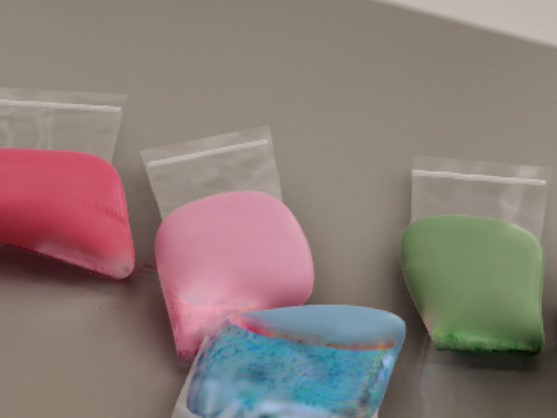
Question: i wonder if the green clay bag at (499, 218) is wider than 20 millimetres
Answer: Yes.

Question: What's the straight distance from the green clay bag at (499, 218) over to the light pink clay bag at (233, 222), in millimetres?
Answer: 79 millimetres.

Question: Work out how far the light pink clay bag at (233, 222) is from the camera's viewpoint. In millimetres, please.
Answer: 641 millimetres.

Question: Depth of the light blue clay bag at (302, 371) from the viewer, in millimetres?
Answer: 599 millimetres.

